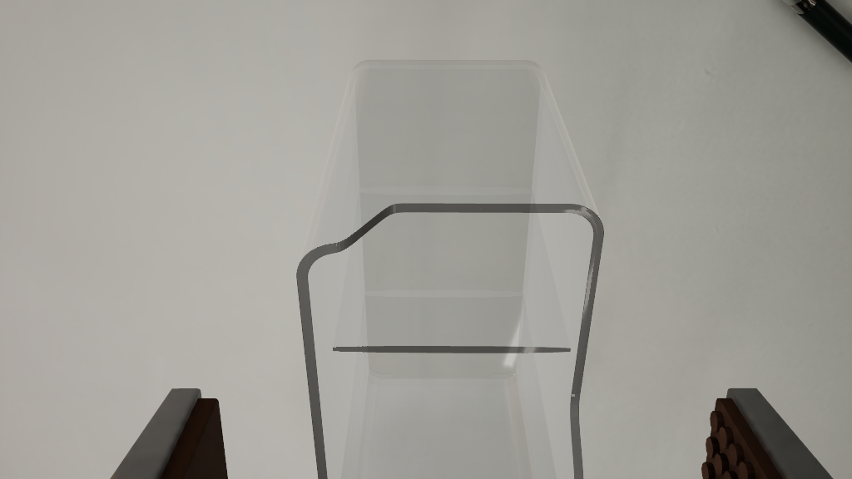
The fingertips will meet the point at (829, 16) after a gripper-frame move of 11 cm to the right, 5 cm up and 11 cm forward.
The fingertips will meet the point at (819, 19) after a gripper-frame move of 10 cm to the right, 5 cm up and 11 cm forward.
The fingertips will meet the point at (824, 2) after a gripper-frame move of 10 cm to the right, 6 cm up and 11 cm forward.
